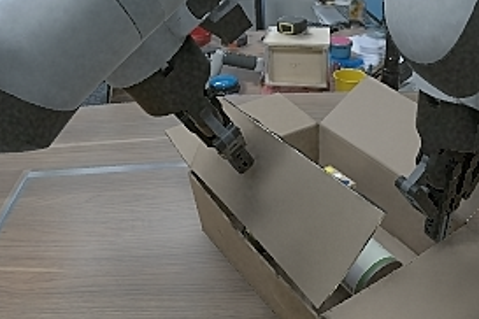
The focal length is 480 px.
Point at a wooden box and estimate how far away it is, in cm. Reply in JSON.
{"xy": [304, 55], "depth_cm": 106.5}
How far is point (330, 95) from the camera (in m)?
1.022
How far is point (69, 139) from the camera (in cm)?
88.2
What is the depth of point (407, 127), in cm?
62.5
